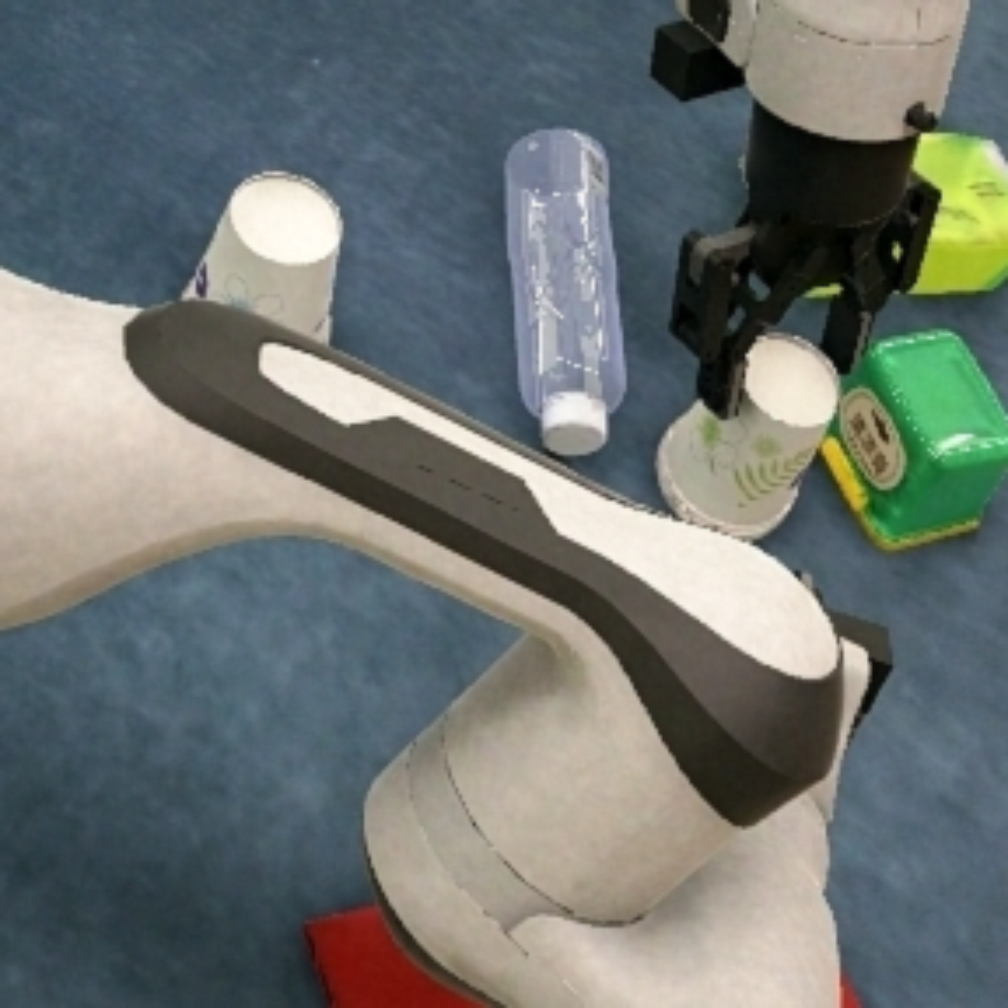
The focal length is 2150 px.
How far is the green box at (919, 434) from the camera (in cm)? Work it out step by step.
True size ≈ 8.2 cm
Endpoints: (854, 470), (993, 394)
Size in pixels = √((993 - 854)² + (470 - 394)²) = 158 px
Depth = focal length × true size / size in pixels = 2150 × 8.2 / 158 = 111.6 cm
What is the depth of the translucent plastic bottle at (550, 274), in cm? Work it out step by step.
True size ≈ 5.4 cm
Endpoints: (511, 278), (615, 269)
Size in pixels = √((615 - 511)² + (278 - 269)²) = 104 px
Depth = focal length × true size / size in pixels = 2150 × 5.4 / 104 = 111.6 cm
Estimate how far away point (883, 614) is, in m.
1.105
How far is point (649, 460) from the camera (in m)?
1.106
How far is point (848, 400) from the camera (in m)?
1.119
